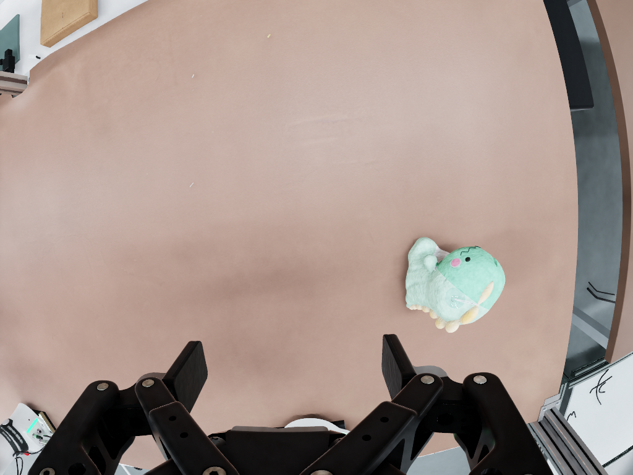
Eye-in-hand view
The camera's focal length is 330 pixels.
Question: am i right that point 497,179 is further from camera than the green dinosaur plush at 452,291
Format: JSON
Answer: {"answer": true}

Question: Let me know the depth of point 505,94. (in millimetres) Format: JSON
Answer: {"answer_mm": 513}

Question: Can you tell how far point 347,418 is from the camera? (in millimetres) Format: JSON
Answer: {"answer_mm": 683}

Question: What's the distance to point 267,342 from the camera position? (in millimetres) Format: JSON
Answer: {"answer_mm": 638}

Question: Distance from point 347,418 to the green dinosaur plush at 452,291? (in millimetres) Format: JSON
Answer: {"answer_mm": 450}

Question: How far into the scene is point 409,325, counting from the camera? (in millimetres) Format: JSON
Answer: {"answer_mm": 622}

